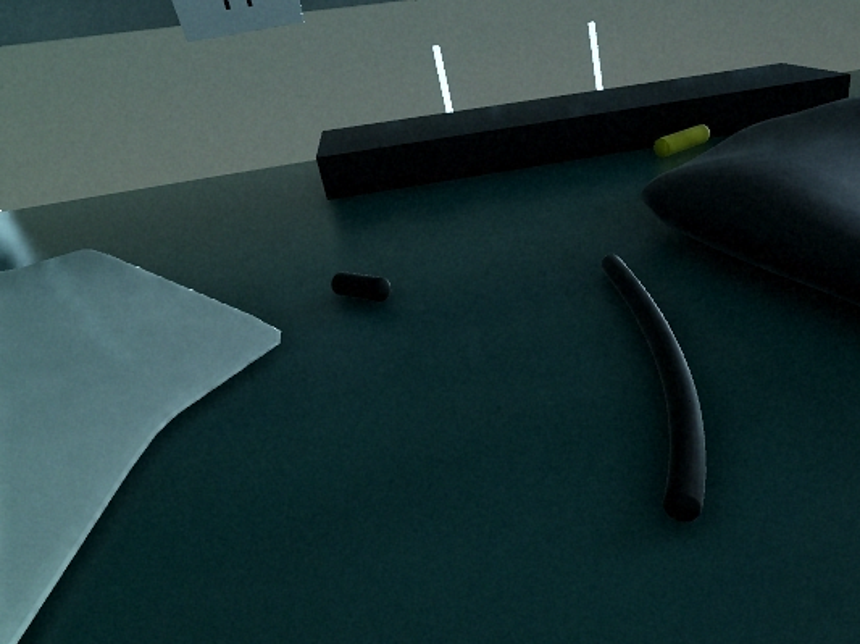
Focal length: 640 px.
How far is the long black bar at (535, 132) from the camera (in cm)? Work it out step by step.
Real span ~ 36.1 cm
Edges: (318, 166), (849, 84)
Span in the image = sqrt((849 - 318)**2 + (166 - 84)**2) = 537 px
Distance from the camera = focal length * real span / span in the image = 640 * 36.1 / 537 = 43.0 cm
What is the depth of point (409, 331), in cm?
22.9
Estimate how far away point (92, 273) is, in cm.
31.4
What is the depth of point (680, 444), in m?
0.143
